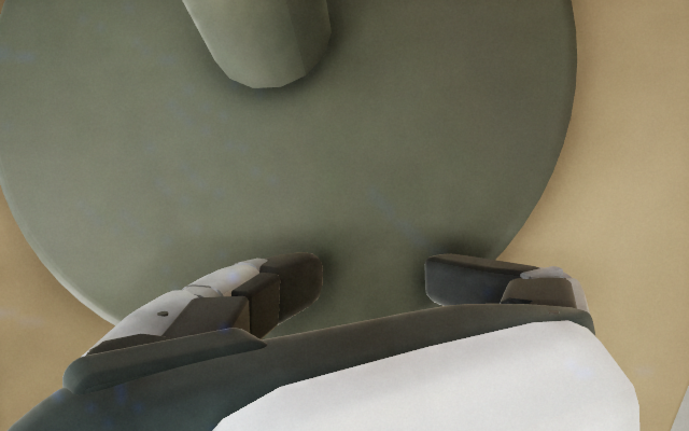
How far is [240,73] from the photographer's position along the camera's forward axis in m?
0.218

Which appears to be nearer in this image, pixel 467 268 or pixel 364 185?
pixel 467 268

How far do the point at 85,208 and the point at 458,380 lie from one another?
6.70 inches

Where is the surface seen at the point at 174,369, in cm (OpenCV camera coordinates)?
(-2.7, 2.4, 11.1)

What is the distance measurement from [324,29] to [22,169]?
0.114m

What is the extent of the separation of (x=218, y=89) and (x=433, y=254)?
0.298 ft

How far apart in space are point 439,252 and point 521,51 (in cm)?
7.2

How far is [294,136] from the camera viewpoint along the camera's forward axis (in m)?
0.232

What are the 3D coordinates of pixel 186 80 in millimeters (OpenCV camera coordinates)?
(-54, -46, 236)

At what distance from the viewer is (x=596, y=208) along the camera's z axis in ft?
0.826

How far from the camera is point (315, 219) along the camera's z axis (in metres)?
0.230

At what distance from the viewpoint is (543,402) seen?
0.350 feet

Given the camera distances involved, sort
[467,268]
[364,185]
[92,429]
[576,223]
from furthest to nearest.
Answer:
1. [576,223]
2. [364,185]
3. [467,268]
4. [92,429]

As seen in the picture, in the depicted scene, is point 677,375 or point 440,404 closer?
point 440,404

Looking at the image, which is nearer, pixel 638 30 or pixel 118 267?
pixel 118 267

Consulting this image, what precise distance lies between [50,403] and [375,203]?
0.138 metres

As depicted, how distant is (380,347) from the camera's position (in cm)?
11.7

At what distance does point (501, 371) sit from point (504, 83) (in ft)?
0.462

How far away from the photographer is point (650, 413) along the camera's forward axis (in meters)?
0.246

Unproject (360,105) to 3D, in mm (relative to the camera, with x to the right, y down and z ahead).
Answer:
(5, -37, 231)

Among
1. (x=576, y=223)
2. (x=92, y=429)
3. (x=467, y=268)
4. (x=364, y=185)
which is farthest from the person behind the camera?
(x=576, y=223)

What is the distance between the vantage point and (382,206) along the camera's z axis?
0.751 feet

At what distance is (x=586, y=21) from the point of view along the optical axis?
0.256 metres
